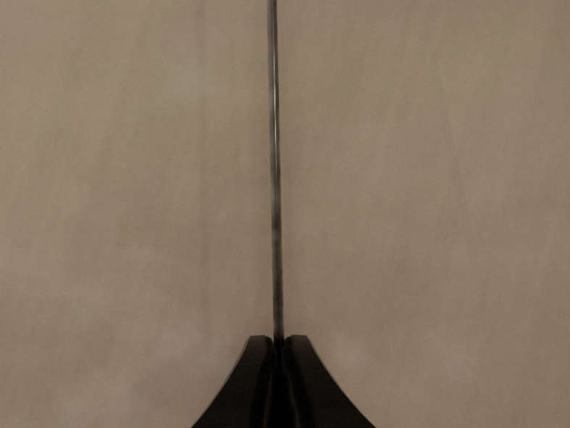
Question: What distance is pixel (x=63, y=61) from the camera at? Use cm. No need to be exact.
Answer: 17 cm from the camera.

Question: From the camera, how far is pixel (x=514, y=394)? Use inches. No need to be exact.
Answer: The camera is 7 in from pixel (x=514, y=394).

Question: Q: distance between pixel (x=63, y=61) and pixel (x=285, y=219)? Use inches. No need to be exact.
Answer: Around 4 in, point to point.

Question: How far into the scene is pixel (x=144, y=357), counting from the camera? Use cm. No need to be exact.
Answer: Roughly 17 cm.

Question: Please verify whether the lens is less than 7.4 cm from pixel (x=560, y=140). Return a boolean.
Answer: false

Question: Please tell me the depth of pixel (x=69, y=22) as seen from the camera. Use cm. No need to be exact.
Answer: Close to 17 cm.

